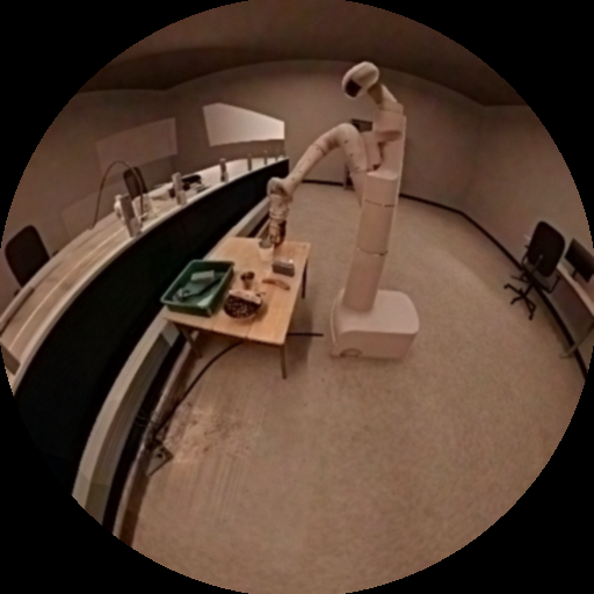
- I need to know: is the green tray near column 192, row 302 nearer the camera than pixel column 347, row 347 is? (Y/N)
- Y
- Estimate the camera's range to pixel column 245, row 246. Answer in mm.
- ~1291 millimeters
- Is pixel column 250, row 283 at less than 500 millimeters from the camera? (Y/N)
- N
